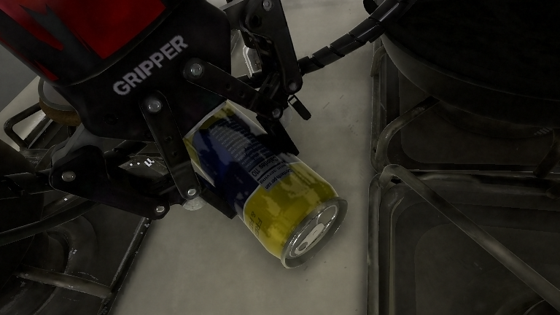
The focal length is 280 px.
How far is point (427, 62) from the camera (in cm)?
15.7
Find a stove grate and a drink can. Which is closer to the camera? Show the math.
Stove grate: at (110, 295), depth ≈ 19.5 cm
Drink can: at (270, 181), depth ≈ 16.5 cm
Compare the depths: 16.5 < 19.5
Closer: drink can
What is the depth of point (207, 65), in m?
0.133
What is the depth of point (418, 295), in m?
0.180
